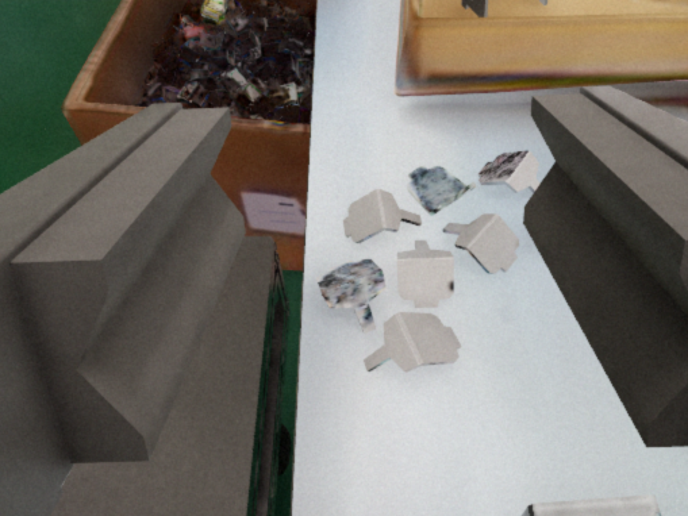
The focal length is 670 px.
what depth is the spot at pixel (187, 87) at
approx. 40.0 inches
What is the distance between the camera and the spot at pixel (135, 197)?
approx. 2.7 inches
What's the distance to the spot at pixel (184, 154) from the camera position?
approx. 3.2 inches
